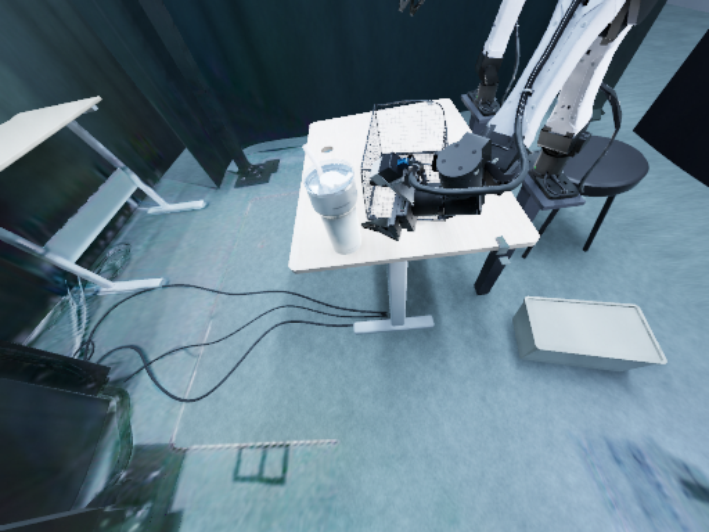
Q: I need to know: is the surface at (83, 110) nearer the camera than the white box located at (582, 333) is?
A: No
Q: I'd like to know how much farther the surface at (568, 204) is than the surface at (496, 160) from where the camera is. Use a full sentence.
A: The additional distance from the camera to the surface at (568, 204), beyond the surface at (496, 160), is 20.9 cm.
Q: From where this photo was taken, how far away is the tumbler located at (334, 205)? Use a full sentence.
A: The range from the camera to the tumbler located at (334, 205) is 46.7 cm.
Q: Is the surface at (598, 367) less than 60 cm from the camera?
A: No
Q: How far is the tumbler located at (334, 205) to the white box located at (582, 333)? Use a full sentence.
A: A straight line from the tumbler located at (334, 205) to the white box located at (582, 333) would be 94.9 cm long.
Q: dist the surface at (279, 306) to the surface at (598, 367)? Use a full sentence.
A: The real-world distance between the surface at (279, 306) and the surface at (598, 367) is approximately 133.8 cm.
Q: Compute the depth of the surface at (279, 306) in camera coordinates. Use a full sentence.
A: Seen from the camera, the surface at (279, 306) lies at a depth of 125.0 cm.
